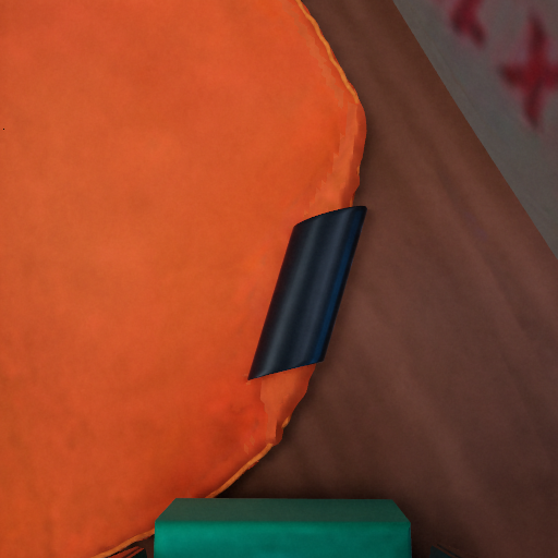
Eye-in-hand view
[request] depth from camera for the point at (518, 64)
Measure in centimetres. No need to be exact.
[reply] About 14 centimetres
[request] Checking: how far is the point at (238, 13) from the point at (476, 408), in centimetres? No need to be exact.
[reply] About 15 centimetres
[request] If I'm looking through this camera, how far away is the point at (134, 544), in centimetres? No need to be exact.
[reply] About 17 centimetres
